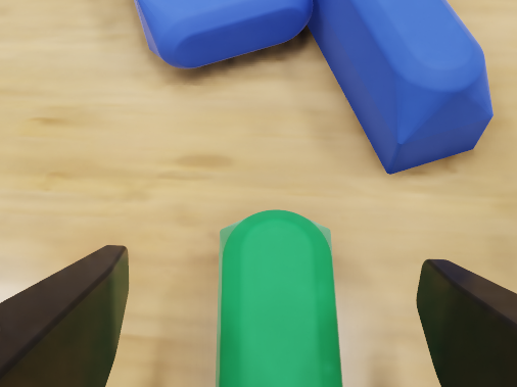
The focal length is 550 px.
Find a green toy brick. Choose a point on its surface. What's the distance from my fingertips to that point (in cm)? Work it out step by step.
Where the fingertips would meet: pixel (271, 277), depth ≈ 10.9 cm
Green toy brick: pixel (286, 275), depth ≈ 13.0 cm
Ahead = object depth − fingertip depth = 13.0 − 10.9 = 2.1 cm
Right of the fingertips ≈ 0.6 cm
Down from the fingertips ≈ 0.3 cm
Distance = √(ahead² + right² + down²) = √(2.1² + 0.6² + 0.3²) = 2.2 cm
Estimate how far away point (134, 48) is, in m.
0.224
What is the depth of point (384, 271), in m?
0.169
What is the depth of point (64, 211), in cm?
19.0
